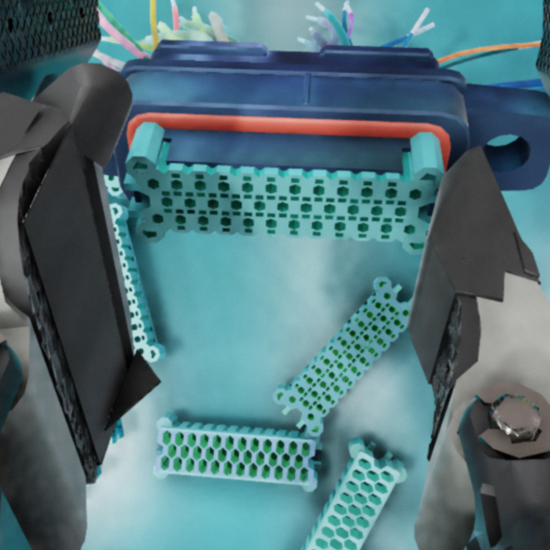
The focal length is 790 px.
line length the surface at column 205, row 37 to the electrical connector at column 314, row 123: 44 mm
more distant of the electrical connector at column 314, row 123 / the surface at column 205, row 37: the surface at column 205, row 37
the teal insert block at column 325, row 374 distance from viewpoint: 240 mm
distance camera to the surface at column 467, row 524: 93 mm
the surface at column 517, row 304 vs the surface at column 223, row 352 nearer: the surface at column 517, row 304
